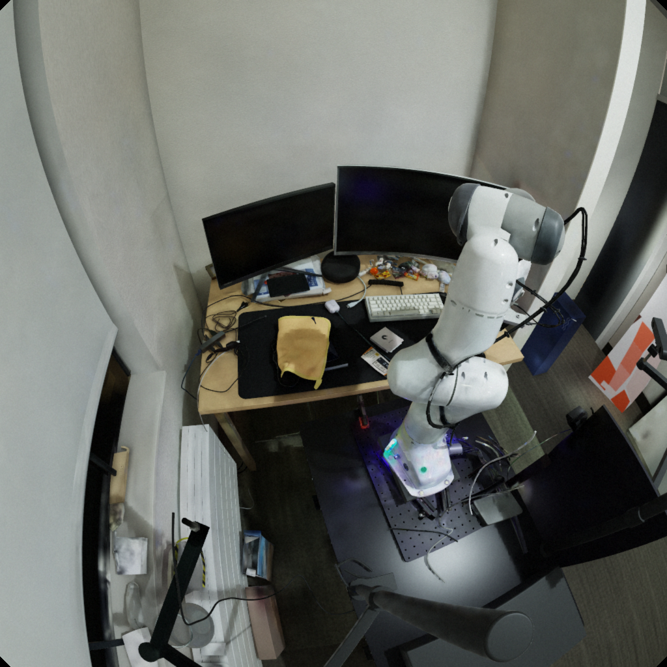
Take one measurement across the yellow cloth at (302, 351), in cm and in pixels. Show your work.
True span ~ 17.3 cm
Edges: (276, 349), (326, 353)
Span in the image = sqrt((326 - 276)**2 + (353 - 349)**2) = 50 px
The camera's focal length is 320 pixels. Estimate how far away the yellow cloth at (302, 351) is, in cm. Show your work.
Depth = focal length * true span / span in the image = 320 * 17.3 / 50 = 110.7 cm
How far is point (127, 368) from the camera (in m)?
0.966
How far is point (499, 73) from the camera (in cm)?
95.6
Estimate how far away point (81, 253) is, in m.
0.639
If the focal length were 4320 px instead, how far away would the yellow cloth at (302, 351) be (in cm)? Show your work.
Depth = focal length * true span / span in the image = 4320 * 17.3 / 50 = 1494.7 cm
